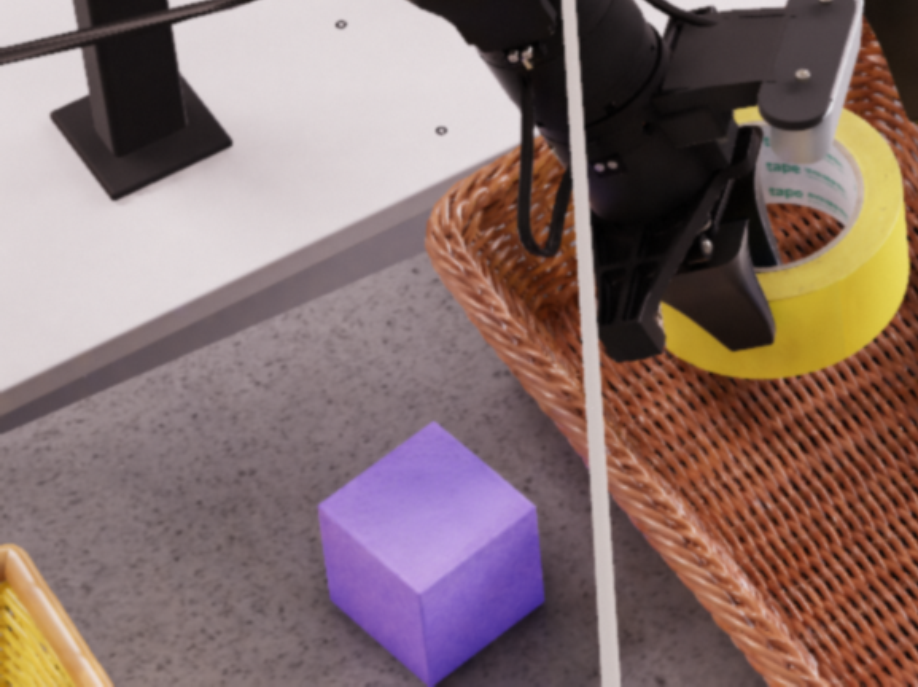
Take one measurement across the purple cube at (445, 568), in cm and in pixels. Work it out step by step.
Actual span ≈ 8.3 cm
Endpoints: (369, 468), (497, 637)
Span in the image = √((497 − 369)² + (637 − 468)²) = 212 px
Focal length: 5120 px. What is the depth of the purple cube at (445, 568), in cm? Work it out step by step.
Depth = focal length × actual span ÷ span in the image = 5120 × 8.3 ÷ 212 = 200.5 cm
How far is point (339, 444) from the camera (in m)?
2.021
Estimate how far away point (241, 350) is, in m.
2.054
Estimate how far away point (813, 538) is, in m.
1.974
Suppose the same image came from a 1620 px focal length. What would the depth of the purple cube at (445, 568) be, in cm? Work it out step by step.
Depth = focal length × actual span ÷ span in the image = 1620 × 8.3 ÷ 212 = 63.4 cm
